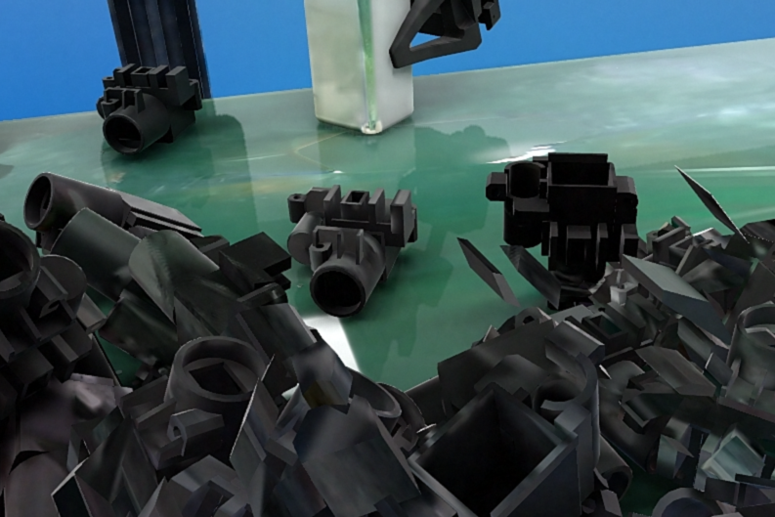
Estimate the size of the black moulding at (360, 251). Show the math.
Real size ≈ 5.6 cm
Opposite edges: (288, 251), (400, 251)
Size in pixels = 400 − 288 = 112 px
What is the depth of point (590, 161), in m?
0.368
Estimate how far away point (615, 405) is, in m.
0.297
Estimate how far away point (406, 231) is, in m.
0.396
